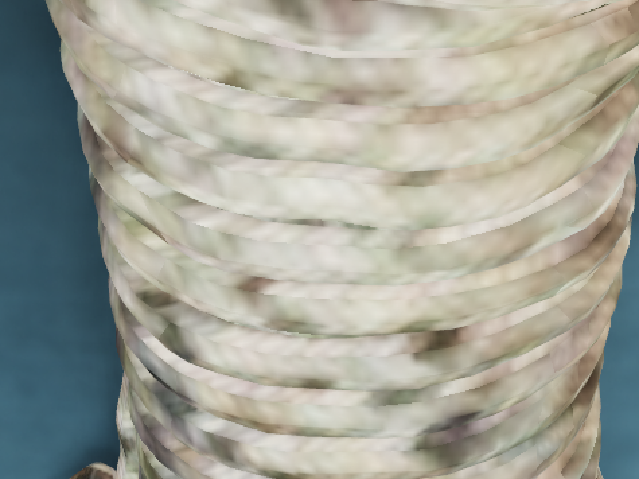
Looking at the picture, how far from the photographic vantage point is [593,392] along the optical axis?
0.11 metres

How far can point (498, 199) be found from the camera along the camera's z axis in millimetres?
81

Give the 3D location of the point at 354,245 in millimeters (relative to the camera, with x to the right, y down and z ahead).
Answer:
(2, 0, 84)

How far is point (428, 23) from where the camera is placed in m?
0.07

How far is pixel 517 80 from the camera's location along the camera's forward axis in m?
0.07

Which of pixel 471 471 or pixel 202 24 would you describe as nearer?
pixel 202 24

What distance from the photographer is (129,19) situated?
7.5 cm

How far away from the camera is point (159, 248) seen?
3.67 inches

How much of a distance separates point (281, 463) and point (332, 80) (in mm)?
38

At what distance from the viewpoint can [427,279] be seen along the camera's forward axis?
0.280 feet

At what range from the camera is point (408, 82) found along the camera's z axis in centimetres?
7.3

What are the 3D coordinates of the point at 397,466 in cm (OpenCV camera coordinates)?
(0.6, 1.6, 9.8)

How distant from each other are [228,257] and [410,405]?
1.8 centimetres

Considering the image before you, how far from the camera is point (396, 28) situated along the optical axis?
7.0 centimetres

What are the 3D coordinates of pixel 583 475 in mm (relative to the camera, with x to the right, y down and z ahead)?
(22, 19, 110)

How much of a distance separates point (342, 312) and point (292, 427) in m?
0.01

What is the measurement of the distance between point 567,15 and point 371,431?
3.6cm

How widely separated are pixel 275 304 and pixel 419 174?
15 millimetres
